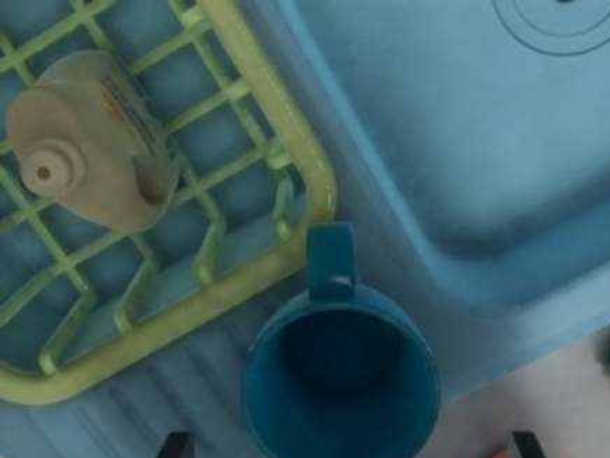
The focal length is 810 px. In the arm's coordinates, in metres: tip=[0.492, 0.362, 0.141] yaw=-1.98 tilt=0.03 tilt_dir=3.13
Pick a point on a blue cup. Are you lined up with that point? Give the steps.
Blue cup: at (308, 408)
Spot straight below the gripper: (351, 358)
Error right in the picture ≈ -0.014 m
Error up in the picture ≈ -0.014 m
Picture right, in the arm's axes = (cos(yaw), sin(yaw)) = (cos(-1.98), sin(-1.98)) = (-0.398, -0.917)
Picture up, in the arm's axes = (-sin(yaw), cos(yaw)) = (0.917, -0.398)
Move = error right · picture right + error up · picture up = -0.014 · (-0.398, -0.917) + (-0.014) · (0.917, -0.398) = (-0.007, 0.018) m
New position = tip + move = (0.492, 0.362) + (-0.007, 0.018) = (0.485, 0.380) m
Length of the move = √((-0.007)² + 0.018²) = 0.019 m
Lined up (within 0.02 m)? 0.019 < 0.02, so yes
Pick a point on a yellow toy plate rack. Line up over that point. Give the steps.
Yellow toy plate rack: at (174, 317)
Spot straight below the gripper: (351, 358)
Error right in the picture ≈ -0.057 m
Error up in the picture ≈ 0.016 m
Picture right, in the arm's axes = (cos(yaw), sin(yaw)) = (cos(-1.98), sin(-1.98)) = (-0.398, -0.917)
Picture up, in the arm's axes = (-sin(yaw), cos(yaw)) = (0.917, -0.398)
Move = error right · picture right + error up · picture up = -0.057 · (-0.398, -0.917) + 0.016 · (0.917, -0.398) = (0.037, 0.046) m
New position = tip + move = (0.492, 0.362) + (0.037, 0.046) = (0.529, 0.408) m
Length of the move = √(0.037² + 0.046²) = 0.059 m
Lined up before the move (within 0.02 m)? 0.059 ≥ 0.02, so no
